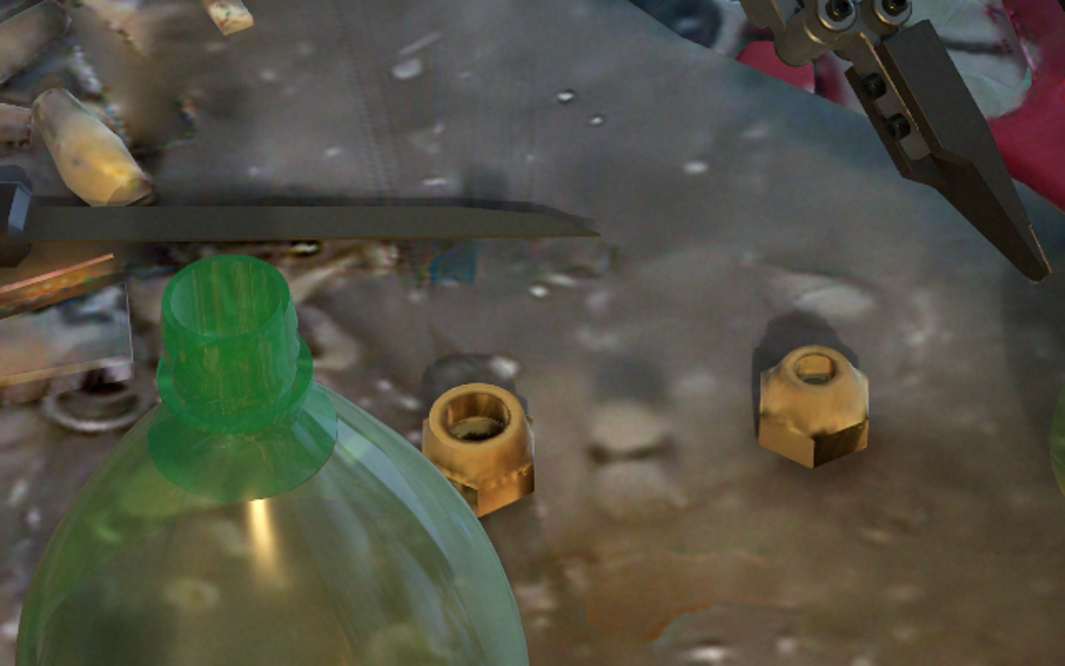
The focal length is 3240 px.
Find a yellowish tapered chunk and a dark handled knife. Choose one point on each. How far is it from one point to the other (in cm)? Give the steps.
Yellowish tapered chunk: pixel (65, 137), depth ~ 80.9 cm
Dark handled knife: pixel (393, 220), depth ~ 78.4 cm
Offset across the image ~ 8.6 cm
Depth offset = 80.9 - 78.4 = 2.5 cm
Total distance = sqrt(offset across the image**2 + depth offset**2) = sqrt(8.6**2 + 2.5**2) = 9.0 cm
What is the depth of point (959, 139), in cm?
67.9
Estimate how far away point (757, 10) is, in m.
0.696
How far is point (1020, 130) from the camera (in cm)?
192.7
